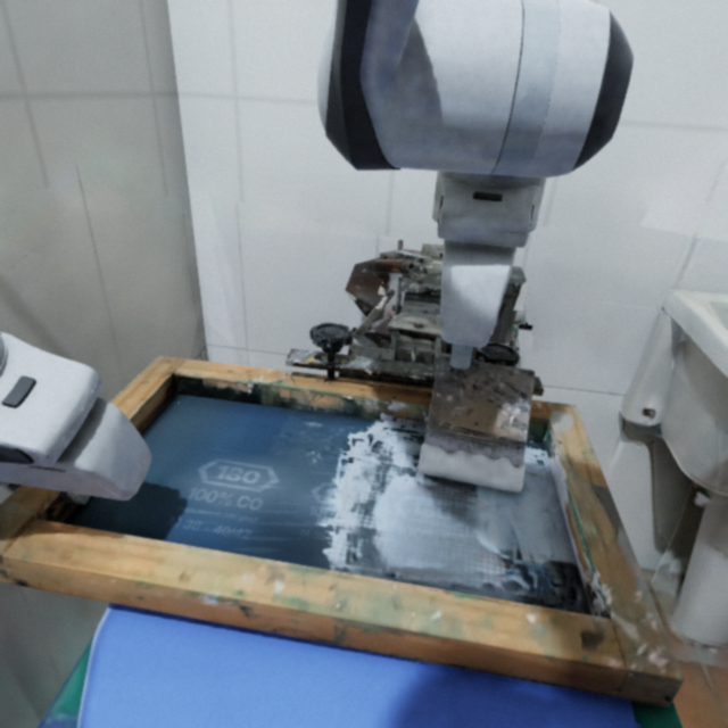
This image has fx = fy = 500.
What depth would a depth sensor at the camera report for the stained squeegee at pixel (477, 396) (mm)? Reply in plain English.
Approximately 496 millimetres.
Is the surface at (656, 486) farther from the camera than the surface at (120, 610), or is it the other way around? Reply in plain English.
The more distant is the surface at (656, 486).
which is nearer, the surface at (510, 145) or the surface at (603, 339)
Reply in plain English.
It's the surface at (510, 145).
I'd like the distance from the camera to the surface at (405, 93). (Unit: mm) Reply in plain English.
It's about 270 millimetres away.
